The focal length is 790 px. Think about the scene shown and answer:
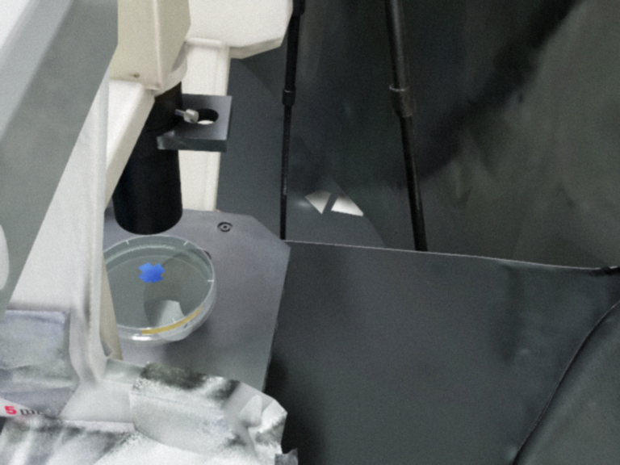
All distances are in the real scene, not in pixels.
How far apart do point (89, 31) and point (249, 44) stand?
1.473 feet

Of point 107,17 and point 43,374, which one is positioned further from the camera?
point 43,374

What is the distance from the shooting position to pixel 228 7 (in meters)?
0.651

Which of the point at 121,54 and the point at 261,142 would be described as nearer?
the point at 121,54

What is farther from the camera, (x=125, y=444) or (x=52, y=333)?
(x=125, y=444)

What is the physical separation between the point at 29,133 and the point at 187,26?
304 mm

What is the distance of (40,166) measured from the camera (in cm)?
19.2

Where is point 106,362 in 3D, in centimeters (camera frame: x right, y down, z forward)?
(-10.1, 6.4, 39.1)

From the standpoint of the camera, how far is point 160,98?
0.451 meters

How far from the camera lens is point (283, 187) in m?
1.485

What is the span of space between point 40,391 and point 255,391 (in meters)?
0.107

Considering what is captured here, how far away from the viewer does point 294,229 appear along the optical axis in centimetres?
196.3

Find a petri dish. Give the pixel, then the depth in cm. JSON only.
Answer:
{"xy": [171, 338], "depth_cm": 54.5}

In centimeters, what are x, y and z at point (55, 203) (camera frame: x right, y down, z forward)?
(-10.0, -1.2, 30.8)

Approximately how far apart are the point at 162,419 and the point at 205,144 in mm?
162

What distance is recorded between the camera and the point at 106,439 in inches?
15.63

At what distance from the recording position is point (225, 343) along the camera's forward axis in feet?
1.817

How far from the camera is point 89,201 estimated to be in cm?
30.7
